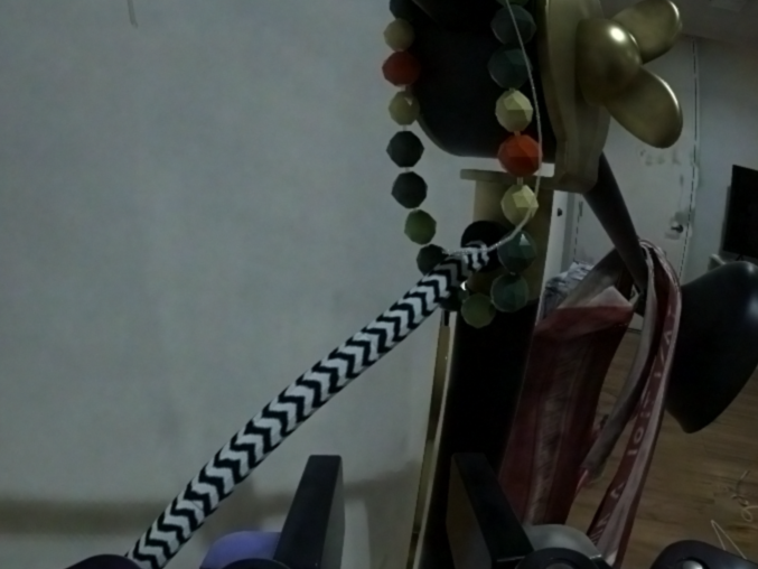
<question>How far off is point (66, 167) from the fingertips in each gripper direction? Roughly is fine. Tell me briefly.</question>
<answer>Should be 6 inches left, 4 inches up and 3 inches forward.</answer>
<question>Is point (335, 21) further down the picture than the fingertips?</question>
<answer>Nope.</answer>
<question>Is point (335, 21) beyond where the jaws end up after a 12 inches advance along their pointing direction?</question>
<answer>Nope.</answer>
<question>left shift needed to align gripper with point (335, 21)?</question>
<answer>Yep.</answer>
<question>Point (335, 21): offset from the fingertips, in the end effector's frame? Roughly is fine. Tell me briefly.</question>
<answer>You'd move 2 inches left, 11 inches up and 9 inches forward.</answer>
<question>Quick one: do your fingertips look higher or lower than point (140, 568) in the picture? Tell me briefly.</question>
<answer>In the picture, the fingertips appear higher than point (140, 568).</answer>
